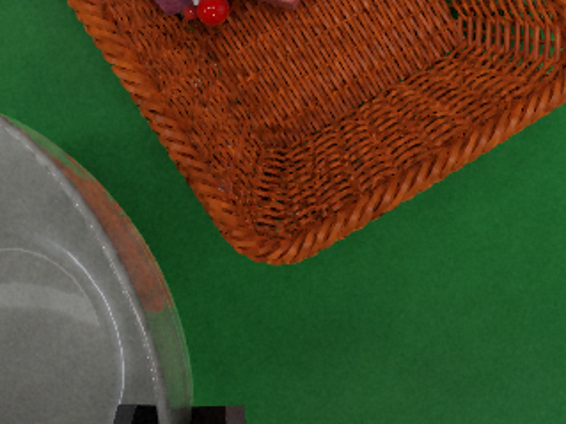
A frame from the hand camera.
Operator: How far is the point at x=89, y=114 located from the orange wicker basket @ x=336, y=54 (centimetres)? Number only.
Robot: 15.2
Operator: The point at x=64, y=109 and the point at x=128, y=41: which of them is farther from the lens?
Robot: point at x=64, y=109
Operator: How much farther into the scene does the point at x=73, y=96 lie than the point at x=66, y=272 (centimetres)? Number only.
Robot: 11.2
